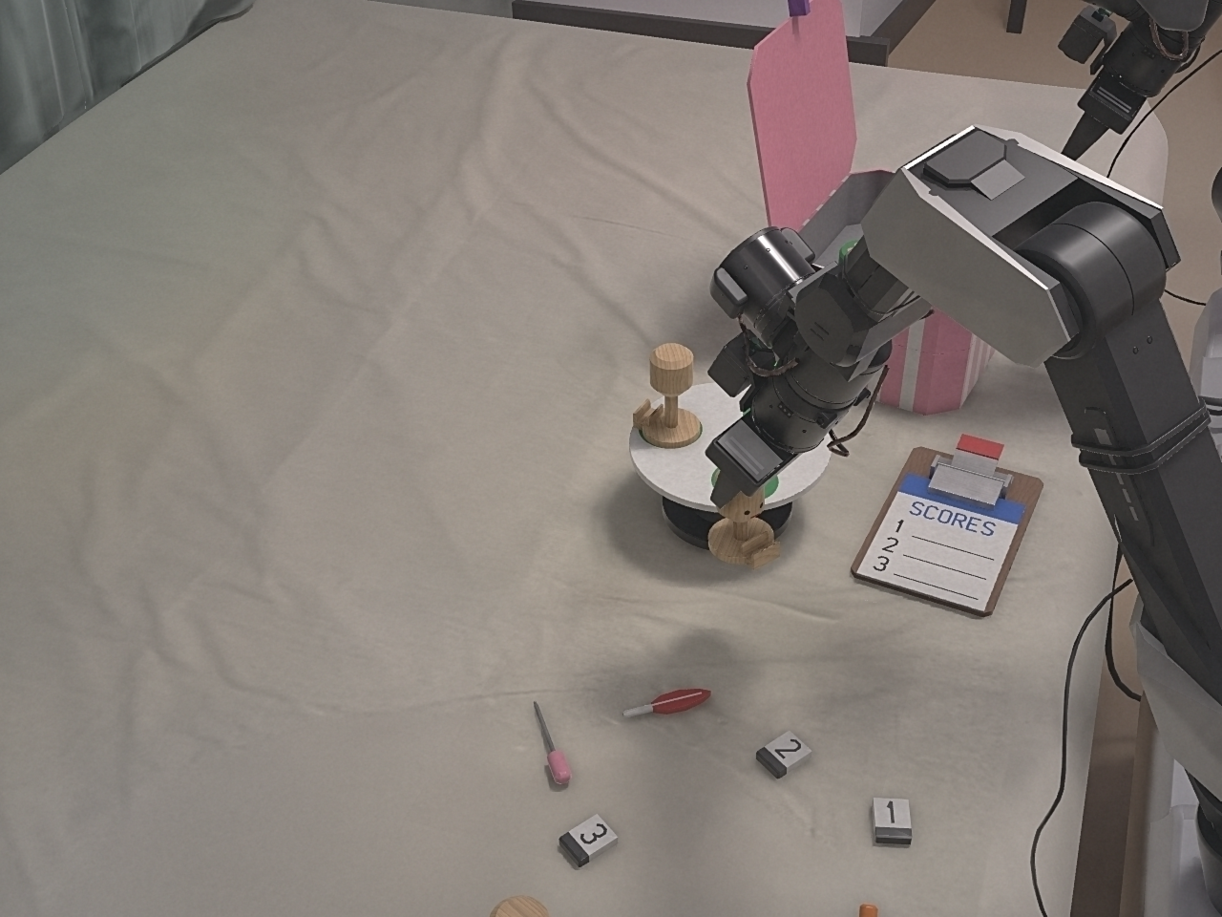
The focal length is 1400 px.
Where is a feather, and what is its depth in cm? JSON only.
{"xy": [668, 701], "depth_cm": 111.8}
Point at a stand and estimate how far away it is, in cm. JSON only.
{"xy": [665, 363], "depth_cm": 120.4}
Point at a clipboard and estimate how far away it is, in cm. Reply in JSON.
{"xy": [979, 466], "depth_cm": 130.9}
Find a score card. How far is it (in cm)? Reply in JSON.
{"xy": [959, 543], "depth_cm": 125.0}
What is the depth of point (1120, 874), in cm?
146.3
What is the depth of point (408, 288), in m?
1.619
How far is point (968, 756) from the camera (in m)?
1.077
